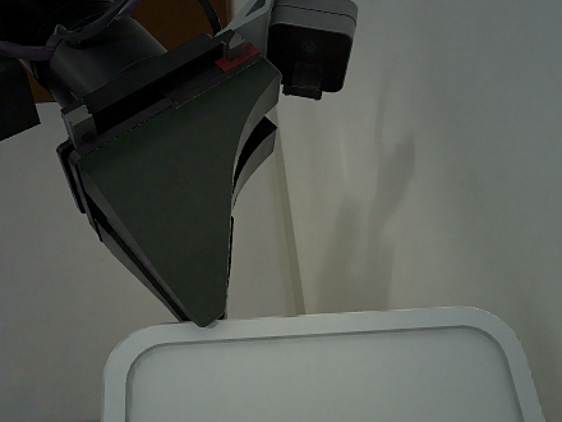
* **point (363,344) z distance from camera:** 0.251 m
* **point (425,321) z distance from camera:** 0.256 m
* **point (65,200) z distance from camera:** 1.169 m
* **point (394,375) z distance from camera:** 0.246 m
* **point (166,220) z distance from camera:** 0.255 m
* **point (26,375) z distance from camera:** 0.995 m
